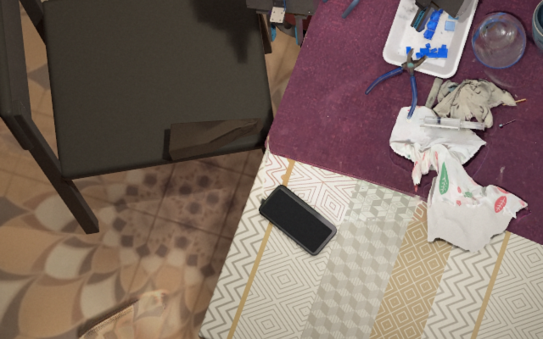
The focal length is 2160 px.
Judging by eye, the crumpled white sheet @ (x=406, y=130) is 4.5m from the camera.
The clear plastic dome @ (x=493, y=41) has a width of 0.1m.
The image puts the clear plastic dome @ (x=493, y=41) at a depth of 4.5m.
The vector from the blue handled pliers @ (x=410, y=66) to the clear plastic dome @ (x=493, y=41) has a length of 0.2m.
